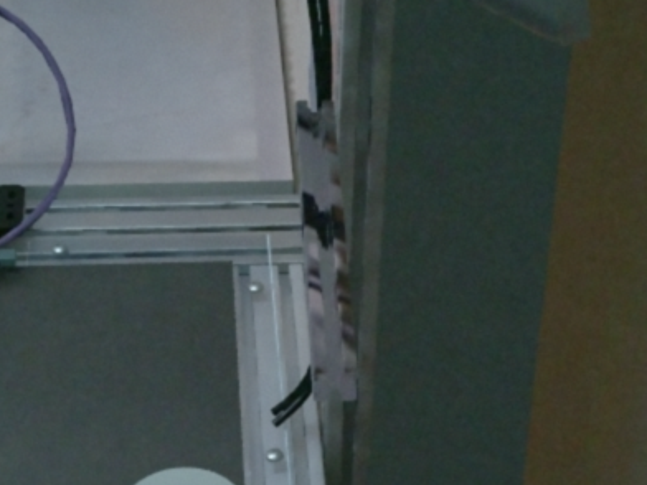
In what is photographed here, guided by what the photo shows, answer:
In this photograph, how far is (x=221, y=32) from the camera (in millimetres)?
1802

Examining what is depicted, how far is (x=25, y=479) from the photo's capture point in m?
1.33

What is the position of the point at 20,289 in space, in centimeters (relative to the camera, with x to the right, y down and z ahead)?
(-22.5, 3.5, 149.7)

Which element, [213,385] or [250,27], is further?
[250,27]

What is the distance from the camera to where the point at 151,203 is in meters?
1.59

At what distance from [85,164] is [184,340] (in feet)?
0.79

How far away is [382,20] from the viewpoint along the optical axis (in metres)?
1.16

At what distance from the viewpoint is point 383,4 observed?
1156 millimetres

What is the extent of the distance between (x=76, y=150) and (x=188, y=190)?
10.3 centimetres

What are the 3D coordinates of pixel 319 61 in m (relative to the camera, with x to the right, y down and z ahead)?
(-0.002, -0.108, 1.212)

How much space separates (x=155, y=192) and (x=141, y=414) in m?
0.28

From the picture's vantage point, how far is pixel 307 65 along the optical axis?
1.50 metres

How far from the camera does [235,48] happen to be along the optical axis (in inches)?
70.05

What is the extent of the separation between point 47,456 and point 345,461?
20.2 cm

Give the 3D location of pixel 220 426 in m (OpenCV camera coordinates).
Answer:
(-0.071, 0.126, 1.381)

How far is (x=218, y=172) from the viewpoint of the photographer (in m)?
1.62

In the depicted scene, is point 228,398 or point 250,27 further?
point 250,27

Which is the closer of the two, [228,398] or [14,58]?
[228,398]

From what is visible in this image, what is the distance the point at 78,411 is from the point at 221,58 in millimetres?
474

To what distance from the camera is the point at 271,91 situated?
5.655 ft

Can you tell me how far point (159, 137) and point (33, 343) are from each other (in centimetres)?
27.8
